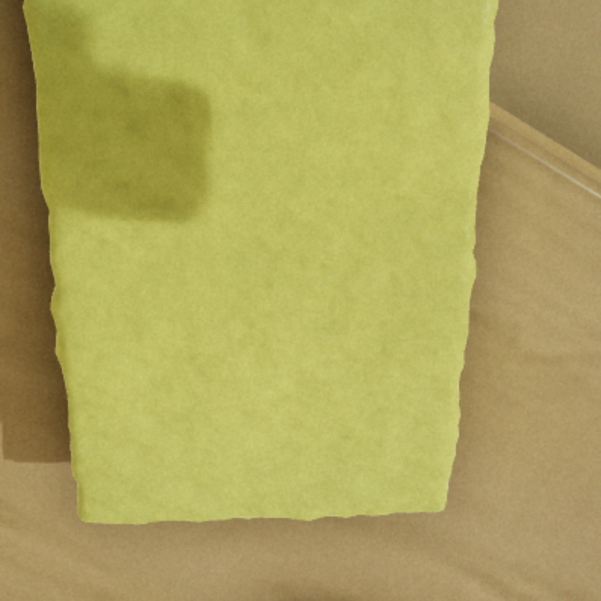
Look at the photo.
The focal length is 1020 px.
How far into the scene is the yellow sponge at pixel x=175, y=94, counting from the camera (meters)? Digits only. 0.152
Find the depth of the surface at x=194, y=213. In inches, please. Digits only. 6.3
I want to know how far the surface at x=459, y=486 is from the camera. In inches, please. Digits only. 8.6
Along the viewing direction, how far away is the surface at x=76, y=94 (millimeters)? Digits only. 151
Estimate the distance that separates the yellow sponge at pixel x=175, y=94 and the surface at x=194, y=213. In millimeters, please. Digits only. 19
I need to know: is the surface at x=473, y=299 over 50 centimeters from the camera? No.
